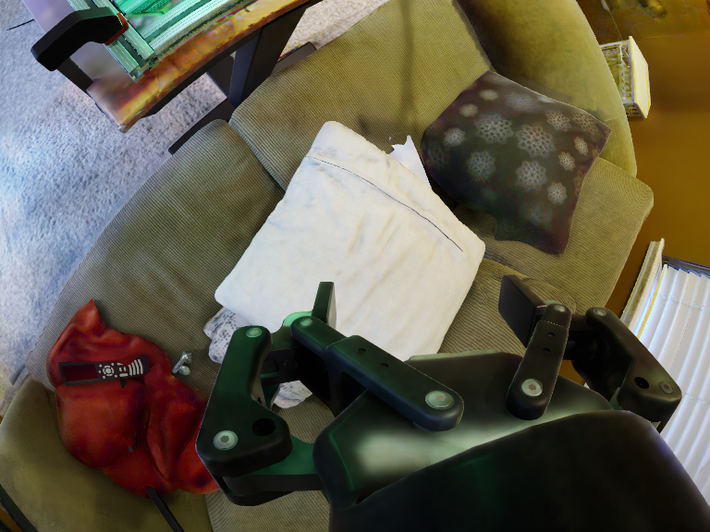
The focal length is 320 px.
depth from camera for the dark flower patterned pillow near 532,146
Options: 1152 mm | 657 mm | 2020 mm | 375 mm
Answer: 657 mm
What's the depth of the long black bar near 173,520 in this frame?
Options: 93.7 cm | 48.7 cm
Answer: 48.7 cm
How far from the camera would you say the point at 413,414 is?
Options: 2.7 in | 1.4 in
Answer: 2.7 in
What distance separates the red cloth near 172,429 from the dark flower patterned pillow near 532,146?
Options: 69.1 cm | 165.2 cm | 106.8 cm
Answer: 106.8 cm
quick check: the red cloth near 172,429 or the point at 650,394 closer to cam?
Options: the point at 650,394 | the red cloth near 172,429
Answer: the point at 650,394
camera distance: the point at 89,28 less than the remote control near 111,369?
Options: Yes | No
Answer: Yes
